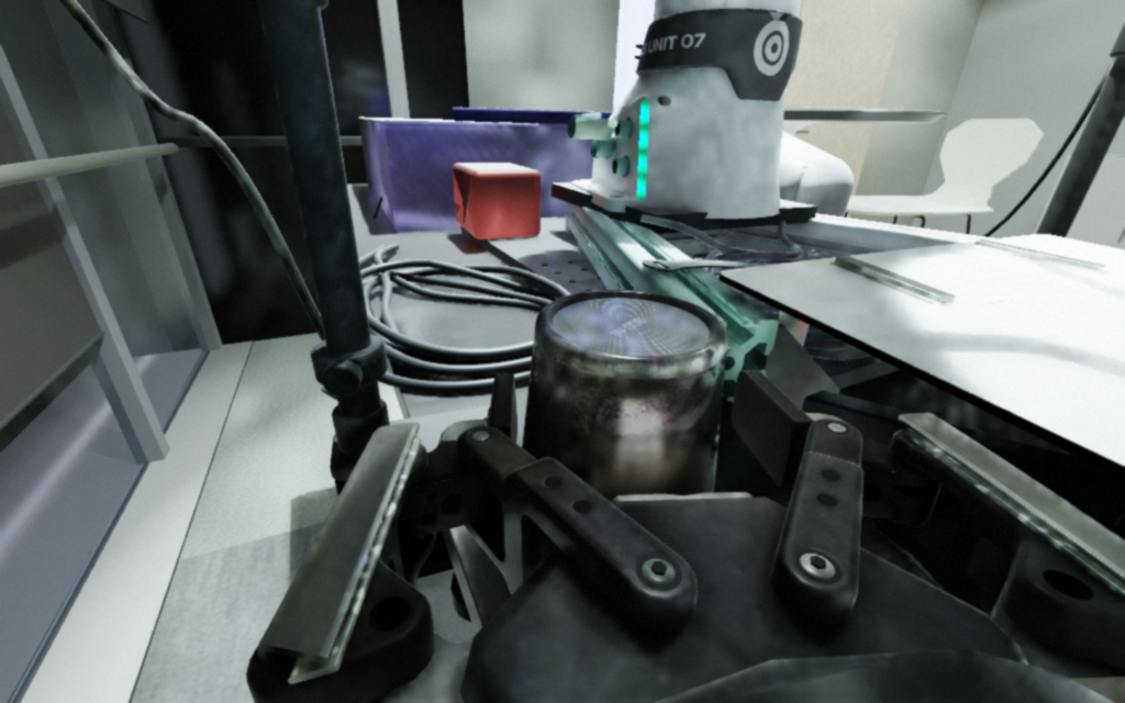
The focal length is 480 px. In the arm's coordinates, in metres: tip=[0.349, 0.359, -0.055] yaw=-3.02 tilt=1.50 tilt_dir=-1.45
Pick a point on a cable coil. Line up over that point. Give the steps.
Cable coil: at (488, 365)
Where the gripper would land: (614, 466)
Error right in the picture ≈ -0.055 m
Error up in the picture ≈ 0.065 m
Picture right, in the arm's axes = (cos(yaw), sin(yaw)) = (cos(-3.02), sin(-3.02)) = (-0.993, -0.121)
Picture up, in the arm's axes = (-sin(yaw), cos(yaw)) = (0.121, -0.993)
Move = error right · picture right + error up · picture up = -0.055 · (-0.993, -0.121) + 0.065 · (0.121, -0.993) = (0.062, -0.058) m
Target = tip + move = (0.349, 0.359) + (0.062, -0.058) = (0.411, 0.301) m
Length of the move = √(0.062² + (-0.058)²) = 0.085 m
Lined up already (within 0.02 m)? 0.085 ≥ 0.02, so no
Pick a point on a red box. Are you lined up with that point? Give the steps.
Red box: at (507, 189)
Where the gripper would land: (614, 466)
Error right in the picture ≈ -0.060 m
Error up in the picture ≈ 0.355 m
Picture right, in the arm's axes = (cos(yaw), sin(yaw)) = (cos(-3.02), sin(-3.02)) = (-0.993, -0.121)
Picture up, in the arm's axes = (-sin(yaw), cos(yaw)) = (0.121, -0.993)
Move = error right · picture right + error up · picture up = -0.060 · (-0.993, -0.121) + 0.355 · (0.121, -0.993) = (0.103, -0.345) m
Target = tip + move = (0.349, 0.359) + (0.103, -0.345) = (0.452, 0.014) m
Length of the move = √(0.103² + (-0.345)²) = 0.360 m
Lined up (within 0.02 m)? 0.360 ≥ 0.02, so no
